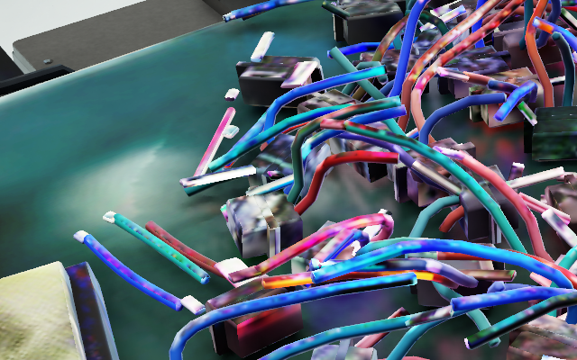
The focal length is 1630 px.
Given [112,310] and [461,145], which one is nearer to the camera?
[112,310]

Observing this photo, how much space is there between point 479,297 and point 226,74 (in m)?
0.224

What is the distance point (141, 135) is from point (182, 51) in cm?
6.3

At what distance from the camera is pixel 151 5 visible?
61.11 inches

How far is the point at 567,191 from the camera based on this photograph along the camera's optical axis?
1.638 ft

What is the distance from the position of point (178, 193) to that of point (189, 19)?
990 mm

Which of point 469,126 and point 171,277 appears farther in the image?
point 469,126

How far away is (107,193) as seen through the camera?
21.57 inches

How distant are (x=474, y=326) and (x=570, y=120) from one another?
0.099 meters

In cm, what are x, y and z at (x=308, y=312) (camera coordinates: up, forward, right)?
(-3.9, 48.2, 0.6)

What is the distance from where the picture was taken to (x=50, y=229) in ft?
1.746

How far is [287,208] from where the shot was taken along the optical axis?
0.506 m

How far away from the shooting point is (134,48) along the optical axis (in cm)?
148.1

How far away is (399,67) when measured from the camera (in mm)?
546

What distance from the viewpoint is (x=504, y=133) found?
558 millimetres

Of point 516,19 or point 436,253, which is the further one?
point 516,19

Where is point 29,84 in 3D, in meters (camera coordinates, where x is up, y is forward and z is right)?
(0.037, 0.629, -0.100)
